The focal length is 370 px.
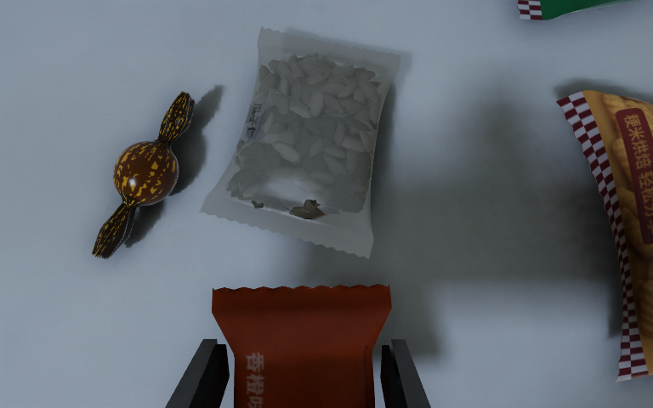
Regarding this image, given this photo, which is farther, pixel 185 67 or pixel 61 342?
pixel 185 67

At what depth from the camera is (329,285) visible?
0.158 metres

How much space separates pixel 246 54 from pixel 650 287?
0.194 m

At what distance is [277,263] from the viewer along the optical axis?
16.0 cm

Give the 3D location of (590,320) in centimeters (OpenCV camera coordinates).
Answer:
(11.0, 4.9, 15.4)

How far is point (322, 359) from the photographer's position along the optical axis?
9.6cm

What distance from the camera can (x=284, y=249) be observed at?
16.1 centimetres

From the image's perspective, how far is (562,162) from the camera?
169mm

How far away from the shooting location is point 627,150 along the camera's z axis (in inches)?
5.42

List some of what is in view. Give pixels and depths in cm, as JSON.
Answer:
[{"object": "orange snack packet", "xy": [266, 325], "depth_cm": 10.4}, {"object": "brown twist wrapped candy", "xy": [155, 168], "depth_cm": 14.7}]

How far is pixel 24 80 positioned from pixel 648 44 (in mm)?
305

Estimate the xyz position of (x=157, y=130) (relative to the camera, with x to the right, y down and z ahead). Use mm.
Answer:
(-79, -34, 174)

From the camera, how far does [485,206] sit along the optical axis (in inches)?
6.48

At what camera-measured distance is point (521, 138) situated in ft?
0.563

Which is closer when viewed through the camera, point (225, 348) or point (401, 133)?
point (225, 348)

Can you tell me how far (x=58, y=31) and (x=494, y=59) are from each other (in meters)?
0.217

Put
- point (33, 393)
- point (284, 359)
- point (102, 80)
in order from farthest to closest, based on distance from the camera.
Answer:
1. point (102, 80)
2. point (33, 393)
3. point (284, 359)

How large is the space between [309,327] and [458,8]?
172 millimetres
